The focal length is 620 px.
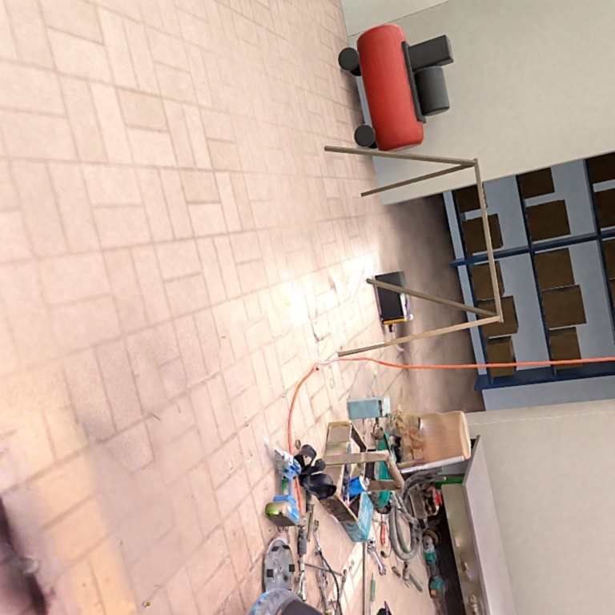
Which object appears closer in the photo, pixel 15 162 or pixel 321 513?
pixel 15 162

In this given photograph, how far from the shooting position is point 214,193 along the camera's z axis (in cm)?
211.3

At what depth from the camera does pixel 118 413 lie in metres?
1.51

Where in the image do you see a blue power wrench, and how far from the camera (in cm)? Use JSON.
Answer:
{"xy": [287, 509], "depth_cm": 205.2}

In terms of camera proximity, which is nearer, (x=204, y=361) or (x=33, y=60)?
(x=33, y=60)

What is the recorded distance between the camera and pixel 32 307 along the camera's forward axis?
52.09 inches

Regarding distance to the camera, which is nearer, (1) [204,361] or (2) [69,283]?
(2) [69,283]

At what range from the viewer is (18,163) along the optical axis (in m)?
1.35

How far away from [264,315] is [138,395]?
2.598ft

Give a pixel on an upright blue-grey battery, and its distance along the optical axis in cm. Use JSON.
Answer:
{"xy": [363, 404], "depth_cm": 290.7}

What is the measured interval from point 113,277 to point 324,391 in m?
1.35

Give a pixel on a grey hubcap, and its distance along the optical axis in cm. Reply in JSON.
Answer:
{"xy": [287, 578], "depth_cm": 211.8}

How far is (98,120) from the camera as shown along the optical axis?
5.316 feet

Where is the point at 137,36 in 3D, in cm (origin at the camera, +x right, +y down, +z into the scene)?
(-50.4, -80.4, 184.8)

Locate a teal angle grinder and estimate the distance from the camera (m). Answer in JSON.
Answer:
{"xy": [428, 545], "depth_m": 3.630}

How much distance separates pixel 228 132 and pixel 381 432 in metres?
1.68

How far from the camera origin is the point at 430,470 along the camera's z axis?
3461mm

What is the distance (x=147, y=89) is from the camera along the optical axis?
1852mm

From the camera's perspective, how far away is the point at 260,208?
95.51 inches

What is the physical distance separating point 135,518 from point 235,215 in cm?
111.4

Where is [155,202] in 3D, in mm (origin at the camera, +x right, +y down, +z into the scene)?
(-437, -301, 1794)
